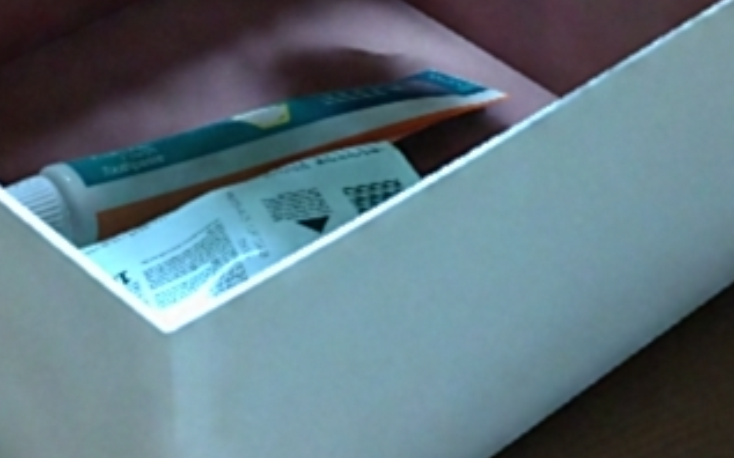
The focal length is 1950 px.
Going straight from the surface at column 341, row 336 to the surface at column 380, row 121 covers 13.6 centimeters.
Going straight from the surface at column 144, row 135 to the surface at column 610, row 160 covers 15.4 centimeters.
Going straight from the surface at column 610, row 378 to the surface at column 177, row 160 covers 11.2 centimeters.
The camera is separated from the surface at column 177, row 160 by 45.4 centimeters.
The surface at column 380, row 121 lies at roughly 48.4 centimeters from the camera.
